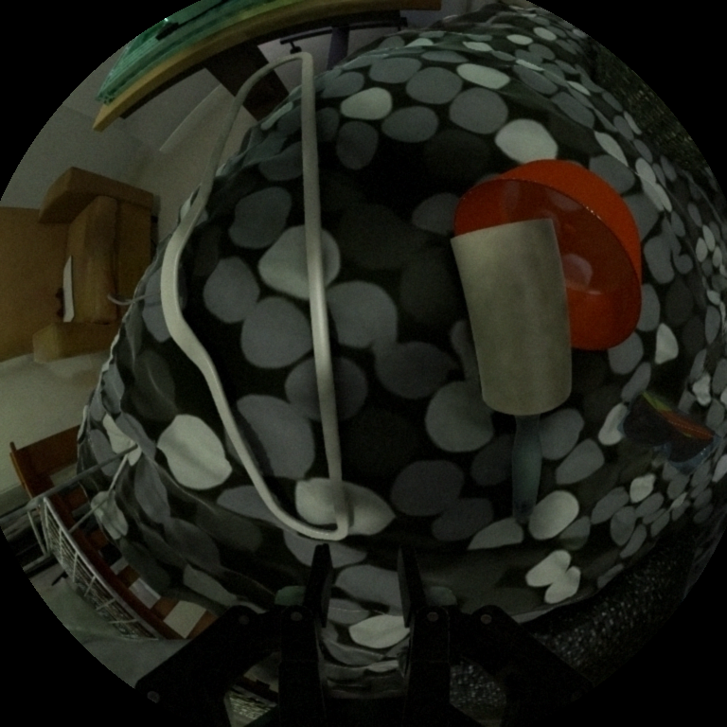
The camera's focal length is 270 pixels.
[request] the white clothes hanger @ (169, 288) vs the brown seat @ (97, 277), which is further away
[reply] the brown seat
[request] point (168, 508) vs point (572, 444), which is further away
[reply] point (168, 508)
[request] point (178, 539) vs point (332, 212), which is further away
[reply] point (178, 539)
